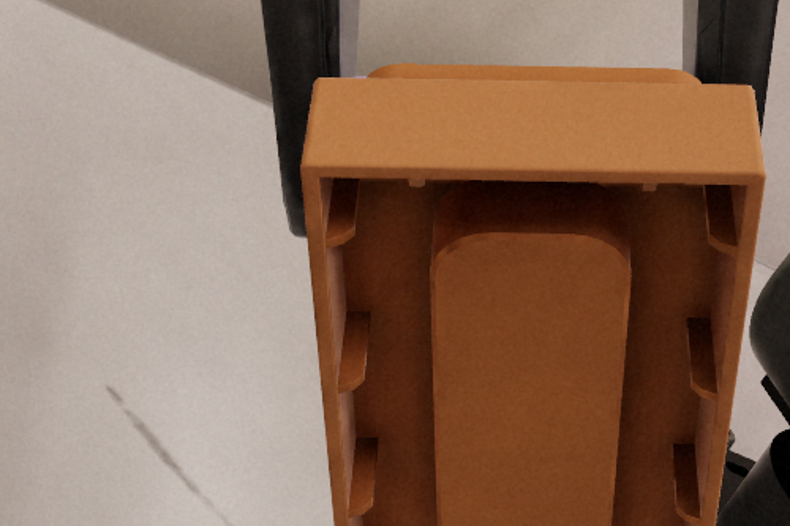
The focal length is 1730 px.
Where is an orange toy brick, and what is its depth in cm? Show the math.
Pixel: (556, 525)
Endpoints: (319, 365), (737, 375)
Size in pixels = √((737 − 319)² + (375 − 365)²) = 418 px
True size ≈ 3.2 cm
Distance from the camera = focal length × true size ÷ size in pixels = 1730 × 3.2 ÷ 418 = 13.2 cm
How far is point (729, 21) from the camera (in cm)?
14.5
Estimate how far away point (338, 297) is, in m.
0.132
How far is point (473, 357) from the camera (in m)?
0.133
